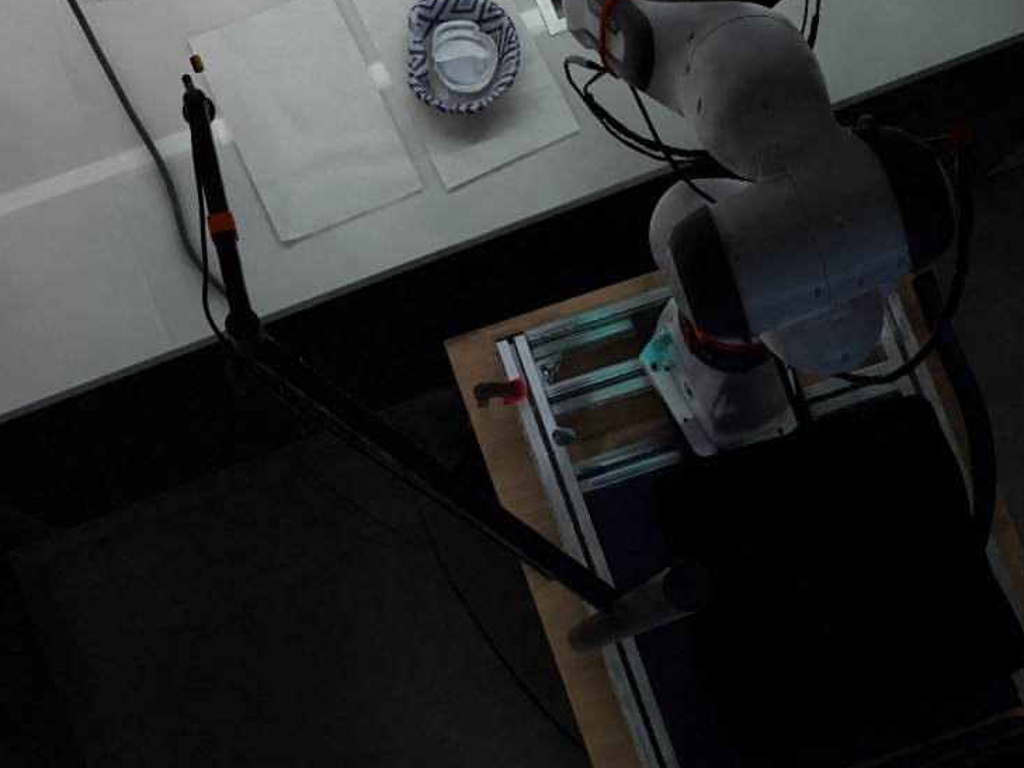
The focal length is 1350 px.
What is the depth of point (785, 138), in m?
1.005
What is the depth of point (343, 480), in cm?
244.8
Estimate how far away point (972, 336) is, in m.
2.558
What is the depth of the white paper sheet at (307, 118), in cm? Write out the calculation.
Actual span ≈ 27.8 cm
Edge pixels: (259, 14), (353, 216)
Span in pixels = √((353 - 259)² + (216 - 14)²) = 223 px
Depth = focal length · actual span / span in pixels = 1350 · 27.8 / 223 = 168.3 cm
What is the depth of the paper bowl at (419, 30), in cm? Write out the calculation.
Actual span ≈ 13.2 cm
Edge pixels: (408, 53), (519, 53)
Span in pixels = 519 - 408 = 111 px
Depth = focal length · actual span / span in pixels = 1350 · 13.2 / 111 = 160.5 cm
